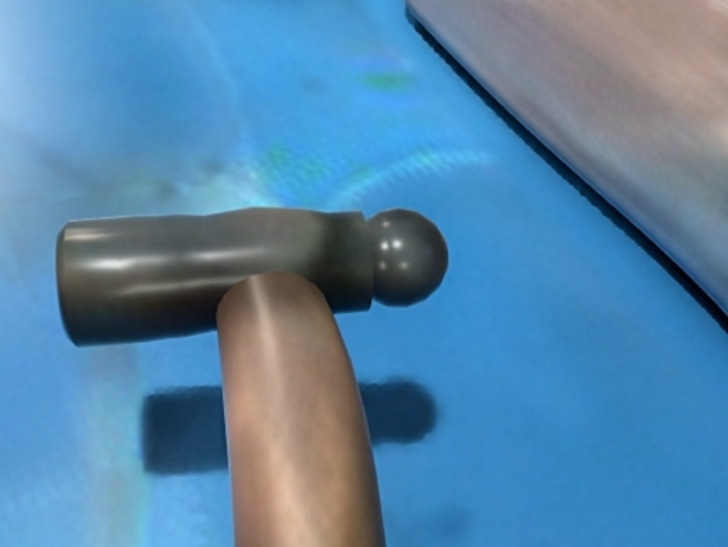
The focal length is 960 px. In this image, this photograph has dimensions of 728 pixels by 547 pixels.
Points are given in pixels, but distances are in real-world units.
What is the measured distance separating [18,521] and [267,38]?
0.202 m

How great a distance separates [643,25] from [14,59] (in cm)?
21.3

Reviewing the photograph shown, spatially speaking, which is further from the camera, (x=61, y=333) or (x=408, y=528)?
(x=61, y=333)

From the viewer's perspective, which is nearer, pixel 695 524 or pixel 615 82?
pixel 695 524

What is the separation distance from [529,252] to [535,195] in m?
0.025

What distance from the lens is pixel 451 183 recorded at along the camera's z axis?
317 millimetres

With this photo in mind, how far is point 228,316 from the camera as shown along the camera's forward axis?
0.171 meters

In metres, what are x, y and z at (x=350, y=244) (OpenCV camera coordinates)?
(-0.003, -0.006, 0.182)

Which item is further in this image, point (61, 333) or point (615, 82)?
point (615, 82)

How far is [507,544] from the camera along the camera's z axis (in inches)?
9.41

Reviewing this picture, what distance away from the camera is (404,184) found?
12.40 inches

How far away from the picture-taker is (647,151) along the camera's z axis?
0.287 metres

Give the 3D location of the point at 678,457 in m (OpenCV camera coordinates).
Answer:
(0.080, 0.047, 0.259)

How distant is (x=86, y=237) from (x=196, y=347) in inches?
3.84

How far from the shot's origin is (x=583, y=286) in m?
0.294

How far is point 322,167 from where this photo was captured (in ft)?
1.038

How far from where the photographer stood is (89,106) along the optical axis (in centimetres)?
32.5
